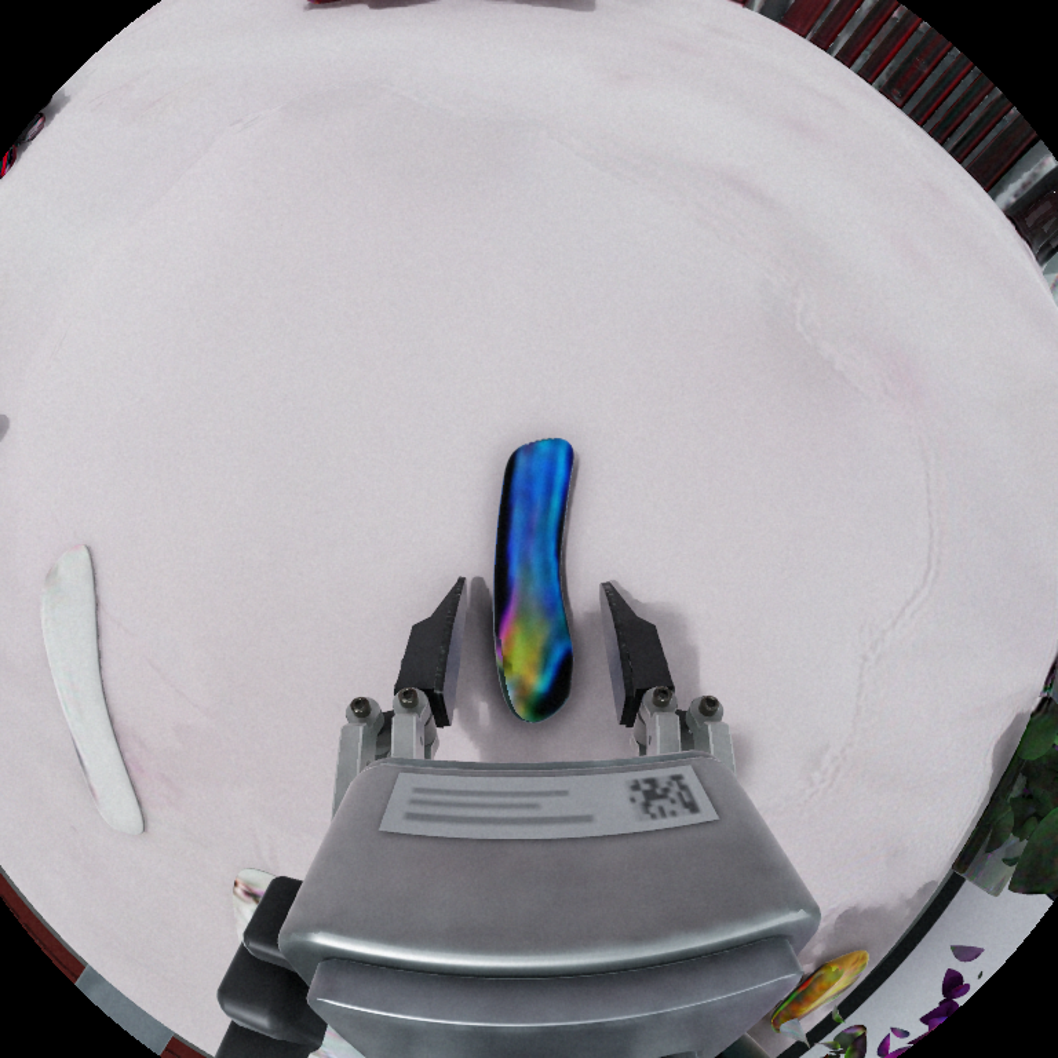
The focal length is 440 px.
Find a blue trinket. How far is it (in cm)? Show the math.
Pixel: (537, 535)
Edges: (532, 722), (534, 440)
Size in the image = sqrt((534 - 532)^2 + (722 - 440)^2) = 282 px
Physical size: about 11.3 cm
Depth = focal length * physical size / size in the image = 440 * 11.3 / 282 = 17.6 cm
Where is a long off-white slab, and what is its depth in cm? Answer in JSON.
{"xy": [110, 788], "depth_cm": 14.1}
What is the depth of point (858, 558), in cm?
19.3
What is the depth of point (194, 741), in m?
0.159
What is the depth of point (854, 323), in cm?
19.5
